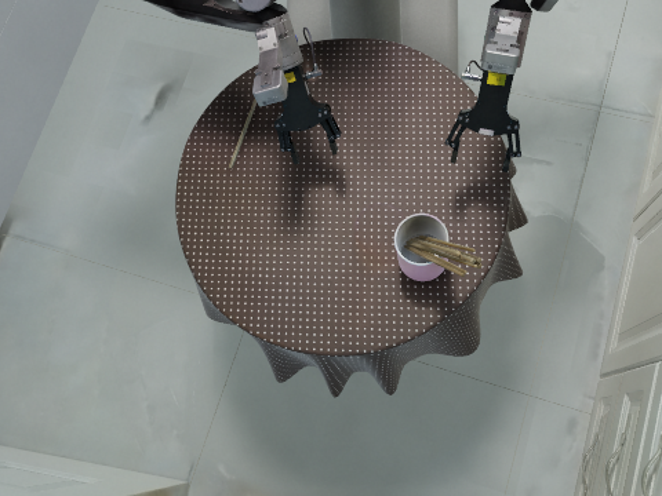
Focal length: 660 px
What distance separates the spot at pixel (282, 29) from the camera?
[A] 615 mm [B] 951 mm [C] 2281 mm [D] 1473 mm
B
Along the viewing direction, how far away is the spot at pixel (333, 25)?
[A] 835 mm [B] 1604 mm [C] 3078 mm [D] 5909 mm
B
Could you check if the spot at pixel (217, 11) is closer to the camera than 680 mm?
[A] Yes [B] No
B
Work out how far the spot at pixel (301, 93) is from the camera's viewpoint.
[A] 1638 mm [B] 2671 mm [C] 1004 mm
C
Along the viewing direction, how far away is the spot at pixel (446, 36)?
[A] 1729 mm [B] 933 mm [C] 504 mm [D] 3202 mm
A
